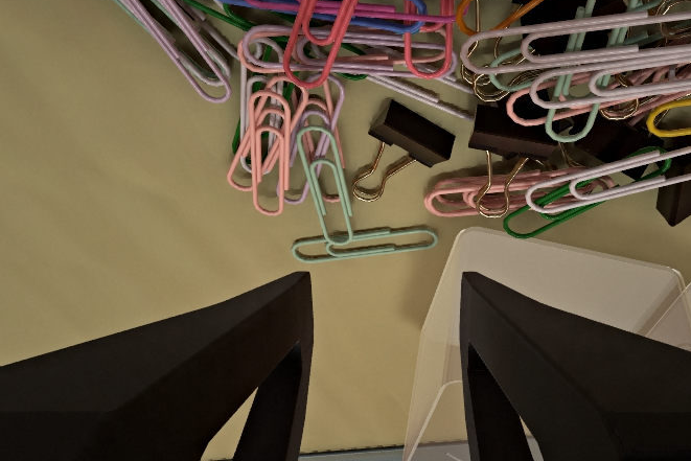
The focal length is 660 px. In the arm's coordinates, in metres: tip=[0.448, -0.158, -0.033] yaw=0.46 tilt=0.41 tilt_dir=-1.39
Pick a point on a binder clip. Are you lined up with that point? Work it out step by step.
Binder clip: at (418, 135)
Going straight down, the gripper lands at: (420, 97)
Offset right in the image ≈ 0.000 m
Offset up in the image ≈ -0.009 m
Image right, in the arm's axes = (cos(yaw), sin(yaw)) = (cos(0.46), sin(0.46)) = (0.896, 0.444)
Image up, in the arm's axes = (-sin(yaw), cos(yaw)) = (-0.444, 0.896)
Move = offset right · image right + offset up · image up = 0.000 · (0.896, 0.444) + (-0.009) · (-0.444, 0.896) = (0.004, -0.008) m
New position = tip + move = (0.448, -0.158) + (0.004, -0.008) = (0.452, -0.166) m
Length of the move = √(0.004² + (-0.008)²) = 0.009 m
Lined up (within 0.02 m)? 0.009 < 0.02, so yes
